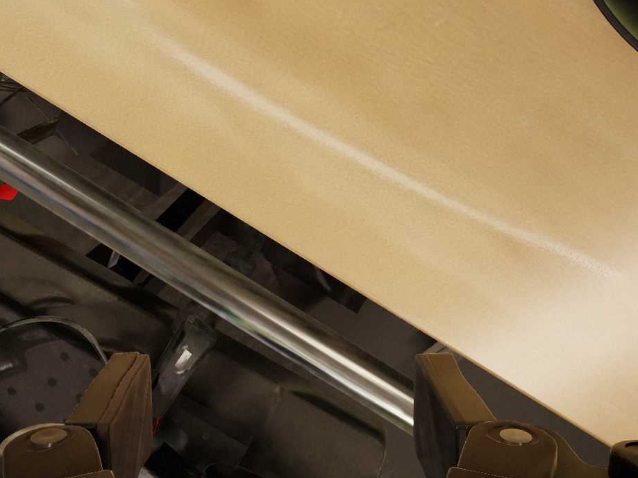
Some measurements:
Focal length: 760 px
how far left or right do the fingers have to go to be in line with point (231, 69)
2.4 centimeters to the left

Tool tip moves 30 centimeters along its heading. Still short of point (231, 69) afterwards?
Nope

